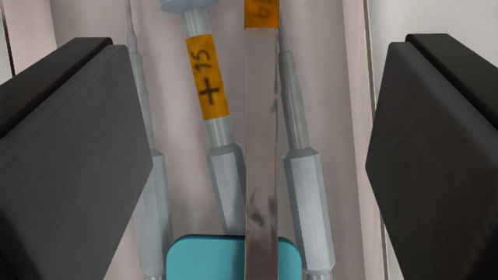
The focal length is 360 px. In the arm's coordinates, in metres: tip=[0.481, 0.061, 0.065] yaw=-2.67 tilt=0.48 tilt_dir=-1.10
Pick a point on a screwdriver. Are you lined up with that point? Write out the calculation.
Screwdriver: at (313, 232)
Spot straight below the gripper: (260, 108)
Offset right in the picture ≈ 0.016 m
Offset up in the picture ≈ -0.036 m
Picture right, in the arm's axes = (cos(yaw), sin(yaw)) = (cos(-2.67), sin(-2.67)) = (-0.891, -0.454)
Picture up, in the arm's axes = (-sin(yaw), cos(yaw)) = (0.454, -0.891)
Move = offset right × picture right + offset up × picture up = 0.016 × (-0.891, -0.454) + (-0.036) × (0.454, -0.891) = (-0.031, 0.025) m
New position = tip + move = (0.481, 0.061) + (-0.031, 0.025) = (0.450, 0.086) m
Length of the move = √((-0.031)² + 0.025²) = 0.040 m
Lined up (within 0.02 m)? 0.040 ≥ 0.02, so no
